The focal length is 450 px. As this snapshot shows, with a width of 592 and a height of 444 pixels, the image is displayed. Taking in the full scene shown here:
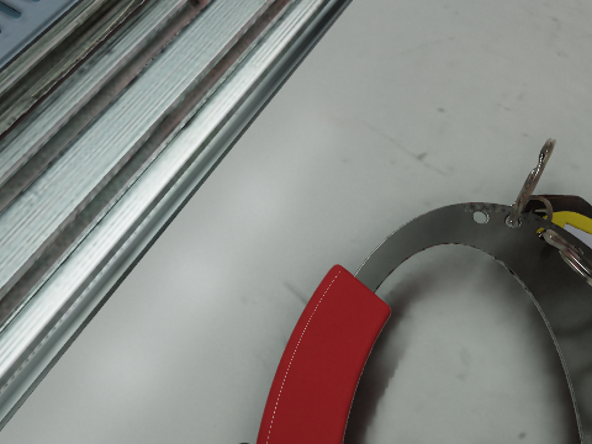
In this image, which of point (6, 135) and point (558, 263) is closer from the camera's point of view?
point (558, 263)

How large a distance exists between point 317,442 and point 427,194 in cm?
8.3

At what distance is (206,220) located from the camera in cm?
14.0

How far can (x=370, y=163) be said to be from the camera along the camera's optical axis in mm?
149

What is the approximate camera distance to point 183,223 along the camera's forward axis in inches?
5.50

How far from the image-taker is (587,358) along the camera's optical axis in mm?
104

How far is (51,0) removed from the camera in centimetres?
18.2

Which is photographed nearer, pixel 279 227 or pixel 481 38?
pixel 279 227

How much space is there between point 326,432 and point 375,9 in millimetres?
154

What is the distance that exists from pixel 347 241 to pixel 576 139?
0.085 m

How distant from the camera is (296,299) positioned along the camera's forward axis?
0.131 m

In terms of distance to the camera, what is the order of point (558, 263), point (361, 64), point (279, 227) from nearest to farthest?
point (558, 263)
point (279, 227)
point (361, 64)

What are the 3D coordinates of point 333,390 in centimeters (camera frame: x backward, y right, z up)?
(-9.7, 0.8, -3.6)

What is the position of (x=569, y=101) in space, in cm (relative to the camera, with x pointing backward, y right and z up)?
(-16.0, 9.4, 4.1)

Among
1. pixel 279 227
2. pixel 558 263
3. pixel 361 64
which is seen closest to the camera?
pixel 558 263

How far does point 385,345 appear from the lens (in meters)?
0.126

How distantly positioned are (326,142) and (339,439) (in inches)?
3.65

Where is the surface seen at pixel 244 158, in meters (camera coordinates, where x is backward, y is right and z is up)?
(-0.150, -0.017, 0.021)

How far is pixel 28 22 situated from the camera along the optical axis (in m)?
0.177

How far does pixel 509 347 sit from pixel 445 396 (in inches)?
0.91

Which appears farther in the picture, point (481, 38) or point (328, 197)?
point (481, 38)

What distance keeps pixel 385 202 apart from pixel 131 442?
9.9 centimetres

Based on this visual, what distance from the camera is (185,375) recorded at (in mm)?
122
